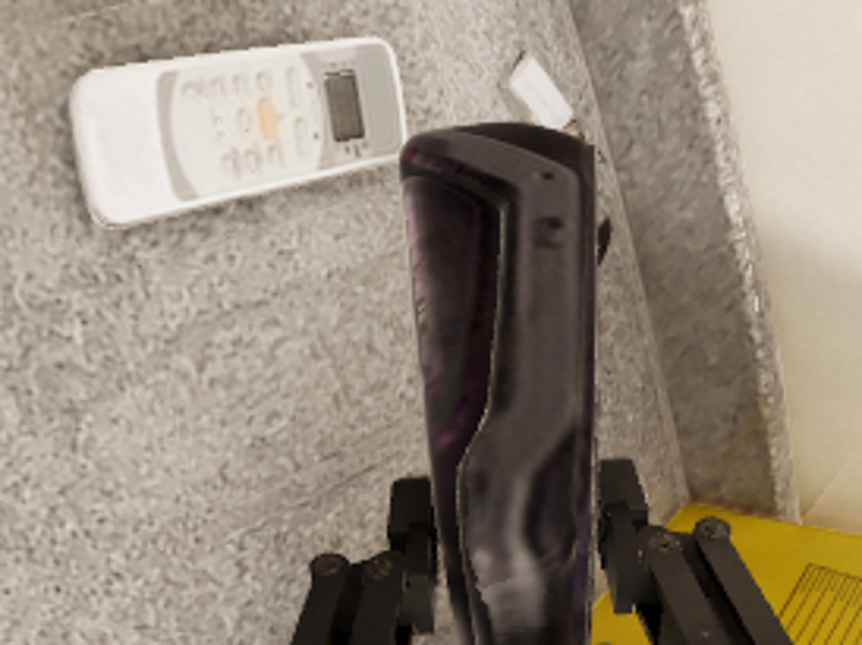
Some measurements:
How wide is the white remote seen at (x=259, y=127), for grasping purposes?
5.2 cm.
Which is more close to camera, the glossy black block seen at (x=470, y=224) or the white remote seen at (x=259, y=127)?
The glossy black block.
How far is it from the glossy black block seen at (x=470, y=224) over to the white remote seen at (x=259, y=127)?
11.1 cm.
